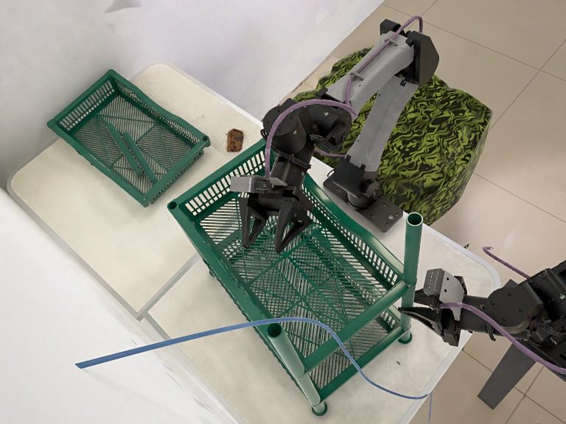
Depth reading at the green basket at pixel (60, 132), in cm?
Answer:
The green basket at pixel (60, 132) sits about 138 centimetres away.
Depth reading at the green plastic rack at pixel (184, 216), in cm?
Answer:
The green plastic rack at pixel (184, 216) sits about 93 centimetres away.
Depth reading at the green pole at pixel (410, 245), in cm?
Answer:
The green pole at pixel (410, 245) sits about 68 centimetres away.
Depth reading at point (89, 143), in cm?
Answer:
Point (89, 143) sits about 142 centimetres away.
Depth reading at point (550, 291), in cm?
Answer:
Point (550, 291) sits about 76 centimetres away.
Depth reading at point (152, 182), in cm?
Answer:
Point (152, 182) sits about 131 centimetres away.
